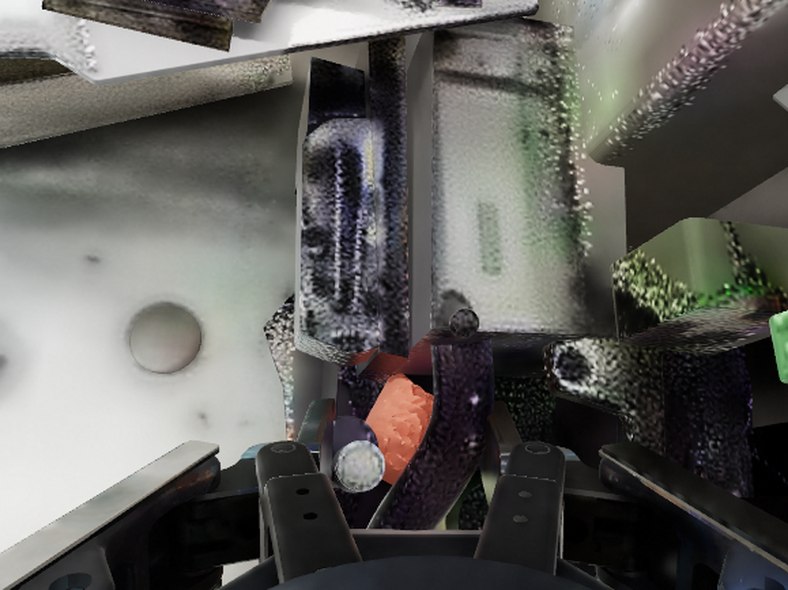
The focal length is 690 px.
Q1. What's the approach distance from the fingertips to the surface at [63, 297]?
A: 2.6 inches
B: 0.6 inches
C: 0.3 inches
D: 1.3 inches
A1. A

Q2. Looking at this frame, should the TCP go left to align with the surface at [63, 297]?
A: No
B: Yes
A2. B

Q3. How far are the gripper fingertips from the surface at [430, 150]?
A: 6.8 inches
B: 31.4 inches
C: 14.6 inches
D: 3.2 inches
A3. D

Q4. on the wrist cam picture how far up or down is the surface at [63, 297] from where the fingers aim
A: 1.1 inches down
B: 1.1 inches up
A4. B

